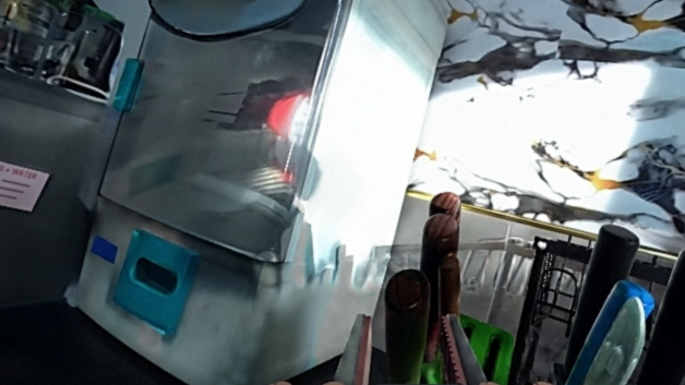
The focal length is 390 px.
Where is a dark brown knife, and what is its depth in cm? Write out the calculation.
Location: (415, 316)
Edges: (385, 326), (427, 326)
Size in pixels = 427 − 385 = 42 px
True size ≈ 2.1 cm
Depth = focal length × true size ÷ size in pixels = 390 × 2.1 ÷ 42 = 19.5 cm
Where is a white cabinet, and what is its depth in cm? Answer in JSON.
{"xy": [203, 178], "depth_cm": 51.2}
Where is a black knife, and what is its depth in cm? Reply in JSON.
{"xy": [681, 309], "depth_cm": 21.9}
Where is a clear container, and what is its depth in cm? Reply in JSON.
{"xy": [84, 33], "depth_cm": 62.9}
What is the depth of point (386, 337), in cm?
20.7
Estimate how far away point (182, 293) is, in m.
0.489
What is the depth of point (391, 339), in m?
0.201
